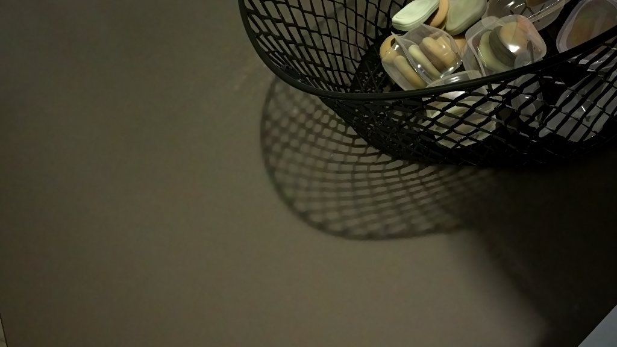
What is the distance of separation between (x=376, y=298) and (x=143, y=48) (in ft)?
0.948

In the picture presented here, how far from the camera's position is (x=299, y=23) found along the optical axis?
0.392 meters

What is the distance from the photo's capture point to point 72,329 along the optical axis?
334mm

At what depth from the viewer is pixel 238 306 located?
0.298 meters

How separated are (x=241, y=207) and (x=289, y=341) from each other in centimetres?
8.7

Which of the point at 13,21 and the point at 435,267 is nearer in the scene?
the point at 435,267

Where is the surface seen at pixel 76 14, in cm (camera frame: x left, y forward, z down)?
(21.2, 51.9, -14.5)

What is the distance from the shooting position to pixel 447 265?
0.868 feet

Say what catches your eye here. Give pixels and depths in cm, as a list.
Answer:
- clear plastic package [426, 47]: 28.7 cm
- black basket [480, 152]: 28.3 cm

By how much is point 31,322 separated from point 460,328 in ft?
0.847

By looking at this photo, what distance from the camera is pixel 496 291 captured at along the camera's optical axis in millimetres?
250

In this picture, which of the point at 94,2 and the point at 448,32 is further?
the point at 94,2

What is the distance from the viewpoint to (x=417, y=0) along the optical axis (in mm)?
316

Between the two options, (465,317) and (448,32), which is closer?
(465,317)

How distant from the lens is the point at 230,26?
0.420 m

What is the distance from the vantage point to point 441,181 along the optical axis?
28.8cm

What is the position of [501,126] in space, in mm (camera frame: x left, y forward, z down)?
(-78, 229, -19)

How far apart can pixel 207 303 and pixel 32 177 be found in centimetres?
20.2
